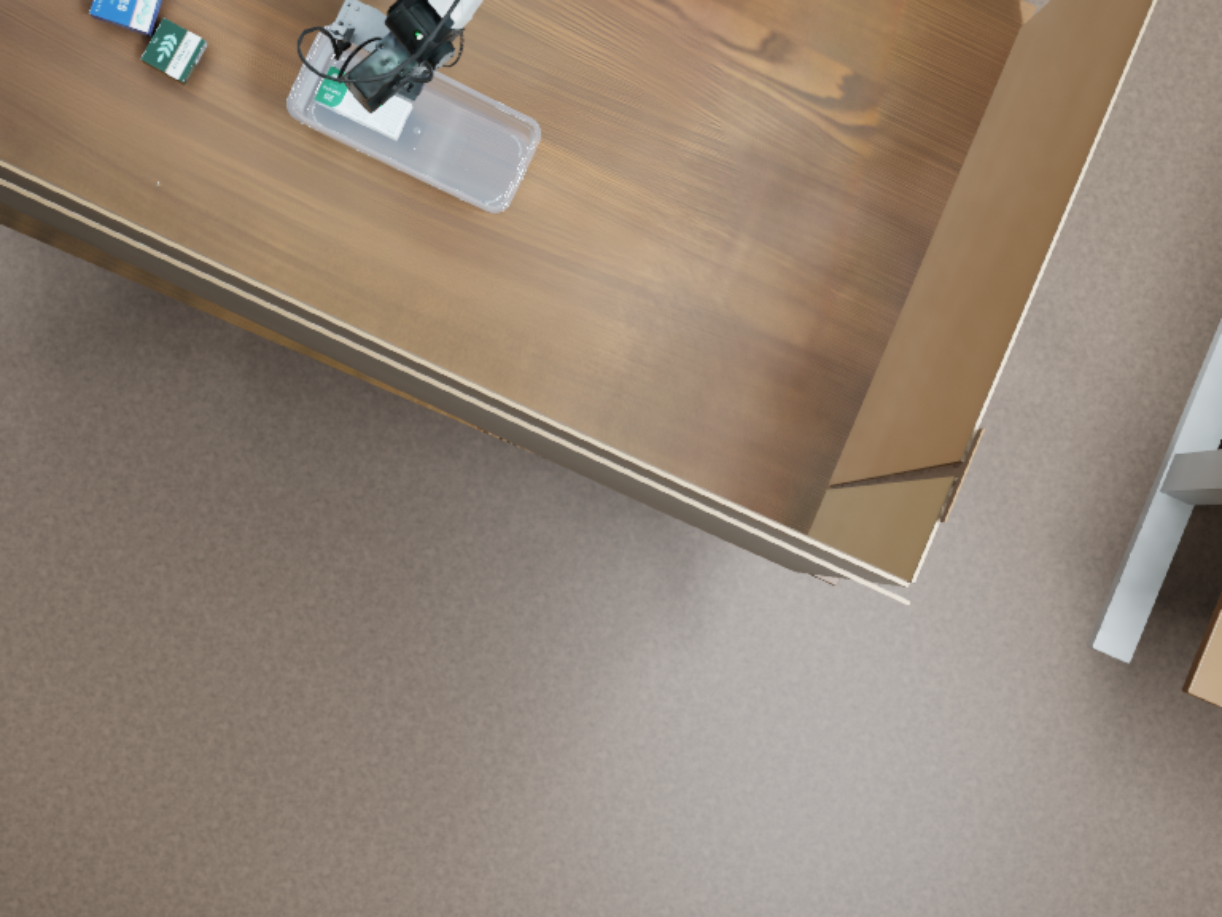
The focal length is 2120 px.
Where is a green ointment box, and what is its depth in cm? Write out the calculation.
Pixel: (172, 61)
Edges: (151, 38), (197, 64)
Span in the image = sqrt((197 - 151)^2 + (64 - 38)^2) = 53 px
Actual span: about 6.8 cm
Distance = focal length * actual span / span in the image = 2120 * 6.8 / 53 = 272.0 cm
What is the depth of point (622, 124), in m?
2.851
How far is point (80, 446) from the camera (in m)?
3.519
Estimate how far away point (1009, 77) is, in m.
2.806
